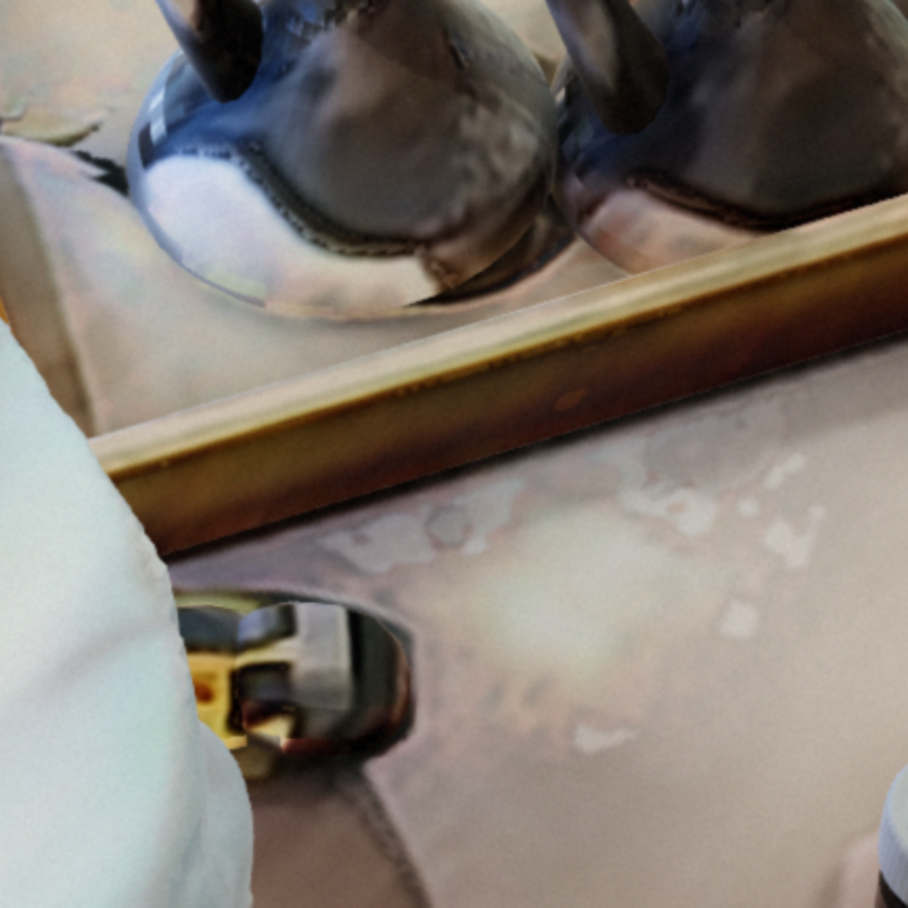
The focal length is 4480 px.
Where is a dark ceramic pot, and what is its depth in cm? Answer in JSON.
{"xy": [350, 149], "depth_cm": 86.7}
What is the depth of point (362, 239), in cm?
87.3
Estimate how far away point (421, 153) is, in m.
0.869
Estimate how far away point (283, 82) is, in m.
0.866
